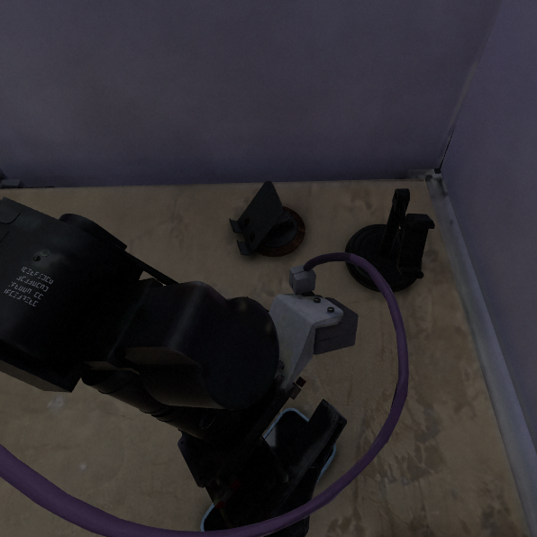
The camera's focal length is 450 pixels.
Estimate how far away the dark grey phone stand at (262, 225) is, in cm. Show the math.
Real size ≈ 9.3 cm
Edge pixels: (247, 207), (286, 254)
Apparent size = sqrt((286 - 247)^2 + (254 - 207)^2) = 61 px
Depth = focal length * real size / apparent size = 450 * 9.3 / 61 = 68.6 cm
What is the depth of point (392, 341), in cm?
59.1
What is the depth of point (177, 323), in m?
0.21
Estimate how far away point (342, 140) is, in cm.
73.7
